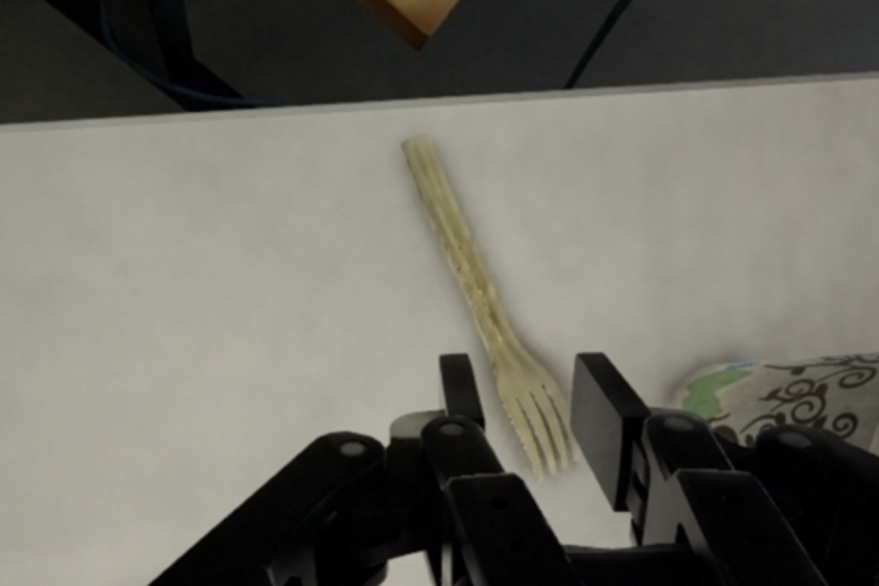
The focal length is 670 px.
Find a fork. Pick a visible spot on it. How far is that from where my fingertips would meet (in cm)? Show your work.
Where the fingertips would meet: pixel (519, 390), depth ~ 17.0 cm
Fork: pixel (521, 376), depth ~ 27.1 cm
Forward = object depth - fingertip depth = 27.1 - 17.0 = 10.1 cm
Right of the fingertips ~ 1.9 cm
Down from the fingertips ~ 0.2 cm
Distance = sqrt(forward**2 + right**2 + down**2) = sqrt(10.1**2 + 1.9**2 + 0.2**2) = 10.3 cm
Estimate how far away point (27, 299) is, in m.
0.237
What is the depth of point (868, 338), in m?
0.326
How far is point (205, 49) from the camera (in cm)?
108.9
